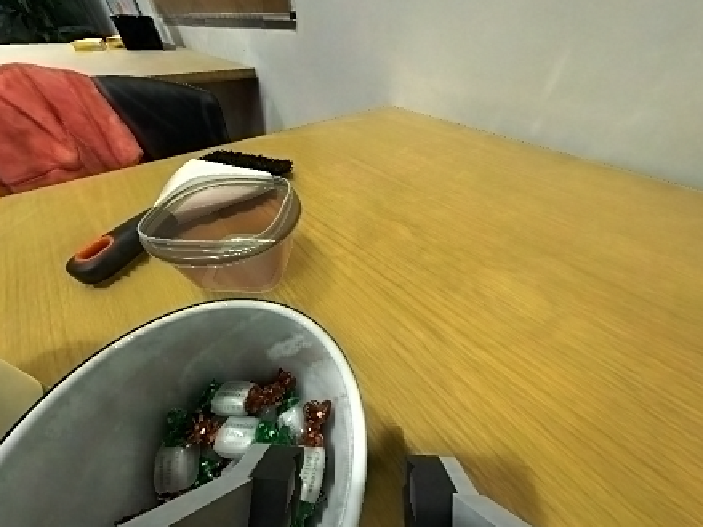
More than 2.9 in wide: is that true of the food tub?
yes

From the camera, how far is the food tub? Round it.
7 in

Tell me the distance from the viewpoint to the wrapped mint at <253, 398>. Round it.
6 in

